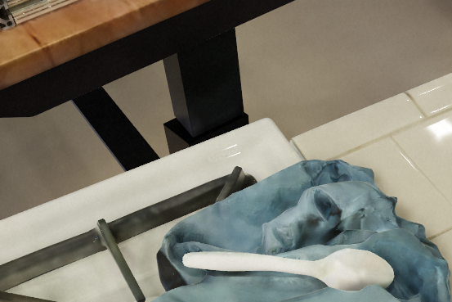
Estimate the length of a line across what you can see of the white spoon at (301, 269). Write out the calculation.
True span ≈ 12.1 cm
Edges: (210, 269), (393, 269)
Apparent span = 393 - 210 = 183 px
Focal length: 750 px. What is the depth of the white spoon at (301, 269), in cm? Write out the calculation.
Depth = focal length * true span / apparent span = 750 * 12.1 / 183 = 49.6 cm
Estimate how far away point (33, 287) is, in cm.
57.5
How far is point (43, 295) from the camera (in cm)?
58.0
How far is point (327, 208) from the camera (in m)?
0.551
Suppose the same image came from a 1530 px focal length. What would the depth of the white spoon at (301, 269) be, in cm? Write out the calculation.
Depth = focal length * true span / apparent span = 1530 * 12.1 / 183 = 101.2 cm
